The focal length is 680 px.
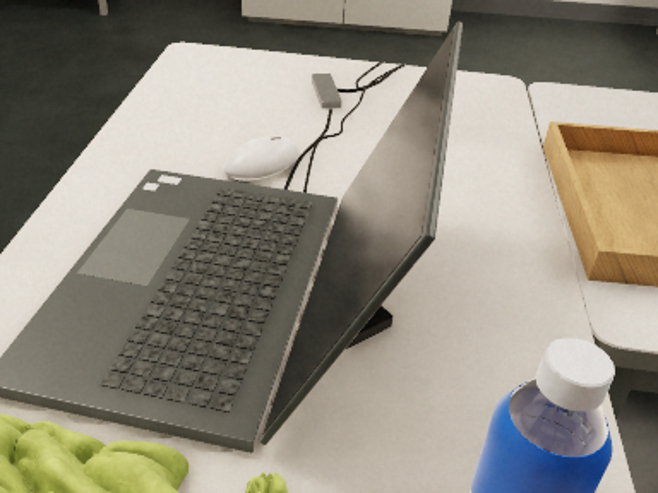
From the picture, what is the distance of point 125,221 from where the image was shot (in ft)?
2.387

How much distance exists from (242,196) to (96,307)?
0.738 ft

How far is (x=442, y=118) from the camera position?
484 mm

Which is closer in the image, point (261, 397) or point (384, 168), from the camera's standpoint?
point (261, 397)

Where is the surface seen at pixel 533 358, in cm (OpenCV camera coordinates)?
(18.4, 10.1, 62.3)

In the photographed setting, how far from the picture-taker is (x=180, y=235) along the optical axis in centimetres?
71.4

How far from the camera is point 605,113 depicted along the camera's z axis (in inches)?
40.67

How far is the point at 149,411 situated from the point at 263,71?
700 mm

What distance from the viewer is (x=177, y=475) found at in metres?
0.493

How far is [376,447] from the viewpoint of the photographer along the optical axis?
536 millimetres

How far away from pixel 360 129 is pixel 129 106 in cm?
33.4

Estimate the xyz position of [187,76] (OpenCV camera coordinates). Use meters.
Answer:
(-0.222, -0.268, 1.067)

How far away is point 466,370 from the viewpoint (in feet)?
1.990

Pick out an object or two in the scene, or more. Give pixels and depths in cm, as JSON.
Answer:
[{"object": "black laptop", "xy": [218, 302], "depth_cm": 63.6}, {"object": "white computer mouse", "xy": [242, 160], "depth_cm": 82.0}, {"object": "grey usb hub", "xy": [324, 86], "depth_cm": 103.1}, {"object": "clear water bottle", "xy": [544, 418], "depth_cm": 34.0}]

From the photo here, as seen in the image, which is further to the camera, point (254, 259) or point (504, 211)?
point (504, 211)

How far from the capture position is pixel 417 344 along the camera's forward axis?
0.628m

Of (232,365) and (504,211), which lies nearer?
(232,365)

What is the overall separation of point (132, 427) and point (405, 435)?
0.708 ft
